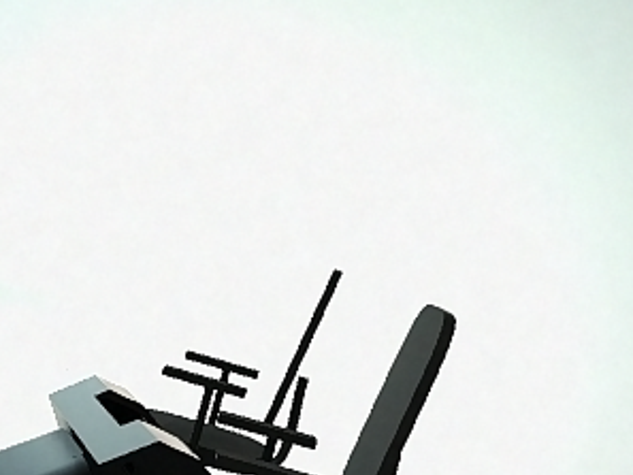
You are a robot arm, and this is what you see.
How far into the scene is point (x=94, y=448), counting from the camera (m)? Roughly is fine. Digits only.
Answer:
0.31
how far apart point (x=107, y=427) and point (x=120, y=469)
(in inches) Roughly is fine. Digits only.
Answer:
1
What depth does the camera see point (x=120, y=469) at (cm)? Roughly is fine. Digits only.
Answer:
30
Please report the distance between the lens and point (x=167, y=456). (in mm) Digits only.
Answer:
303
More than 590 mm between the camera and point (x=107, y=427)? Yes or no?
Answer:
No.
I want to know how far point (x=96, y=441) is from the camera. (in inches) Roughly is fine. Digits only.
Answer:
12
